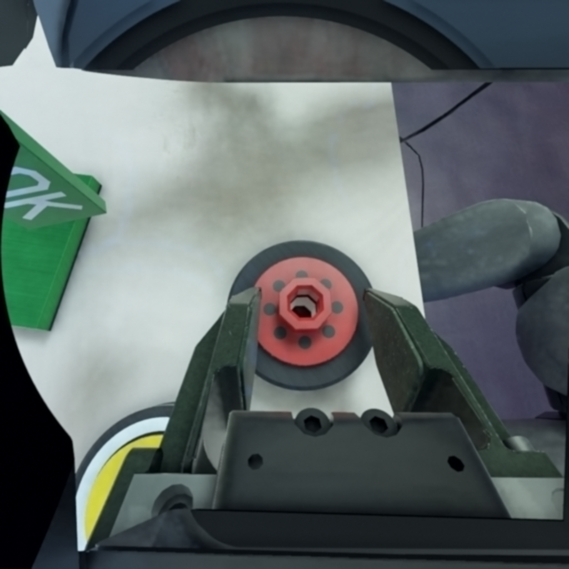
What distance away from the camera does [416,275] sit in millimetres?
163

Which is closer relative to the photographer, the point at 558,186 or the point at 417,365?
the point at 417,365

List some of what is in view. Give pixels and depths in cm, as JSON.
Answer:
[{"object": "red hub", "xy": [279, 317], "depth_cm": 13.0}]

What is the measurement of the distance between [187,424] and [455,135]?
1.451 m

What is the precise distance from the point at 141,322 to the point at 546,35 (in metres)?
0.170

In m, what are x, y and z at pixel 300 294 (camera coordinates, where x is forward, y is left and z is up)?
(0.131, -0.007, -0.004)

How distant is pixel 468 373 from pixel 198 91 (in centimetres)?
22.7

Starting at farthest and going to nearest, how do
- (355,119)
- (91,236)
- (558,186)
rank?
(558,186)
(355,119)
(91,236)

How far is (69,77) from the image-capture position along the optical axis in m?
0.202

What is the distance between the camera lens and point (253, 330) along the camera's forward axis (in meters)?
0.095

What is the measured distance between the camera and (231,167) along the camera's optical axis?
182 millimetres

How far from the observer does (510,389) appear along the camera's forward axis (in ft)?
2.940

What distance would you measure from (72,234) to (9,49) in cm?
18.2

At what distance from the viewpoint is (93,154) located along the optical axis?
18.4 centimetres

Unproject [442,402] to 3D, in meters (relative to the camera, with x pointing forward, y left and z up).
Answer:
(0.074, -0.041, -0.030)

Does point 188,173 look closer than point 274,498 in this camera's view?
No

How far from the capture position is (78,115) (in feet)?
0.633

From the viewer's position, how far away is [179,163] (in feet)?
0.600
